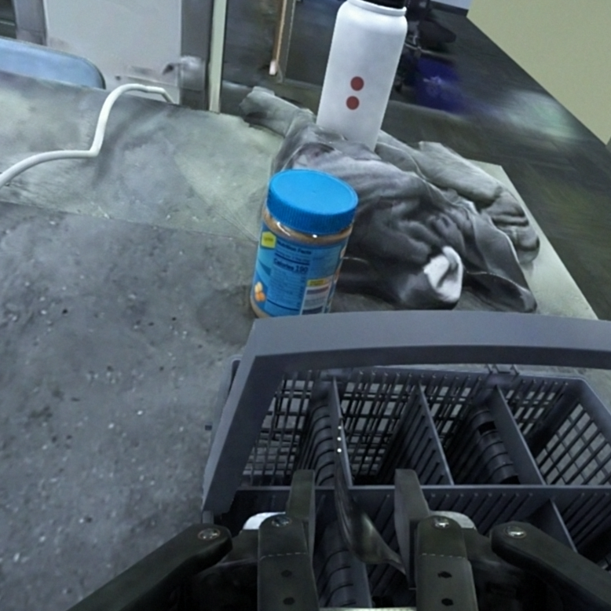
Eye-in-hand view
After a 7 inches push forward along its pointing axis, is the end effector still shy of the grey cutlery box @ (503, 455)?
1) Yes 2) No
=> 2)
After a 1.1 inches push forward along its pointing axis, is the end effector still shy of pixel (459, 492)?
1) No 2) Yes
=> 2)
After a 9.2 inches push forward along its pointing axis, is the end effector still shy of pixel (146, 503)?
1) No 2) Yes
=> 1)
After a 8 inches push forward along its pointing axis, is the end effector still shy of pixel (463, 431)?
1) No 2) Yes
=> 1)
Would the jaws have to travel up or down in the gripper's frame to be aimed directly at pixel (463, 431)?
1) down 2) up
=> 1)
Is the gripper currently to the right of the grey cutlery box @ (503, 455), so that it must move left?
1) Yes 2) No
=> 2)
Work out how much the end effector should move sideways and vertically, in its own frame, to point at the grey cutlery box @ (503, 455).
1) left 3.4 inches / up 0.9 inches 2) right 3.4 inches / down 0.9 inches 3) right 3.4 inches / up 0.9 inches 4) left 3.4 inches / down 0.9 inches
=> 2)
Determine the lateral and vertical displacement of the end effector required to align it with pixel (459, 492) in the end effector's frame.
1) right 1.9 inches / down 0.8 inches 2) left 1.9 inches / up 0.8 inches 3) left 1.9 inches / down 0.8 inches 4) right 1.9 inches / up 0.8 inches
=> 1)
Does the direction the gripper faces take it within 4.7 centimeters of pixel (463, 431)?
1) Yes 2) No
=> 2)
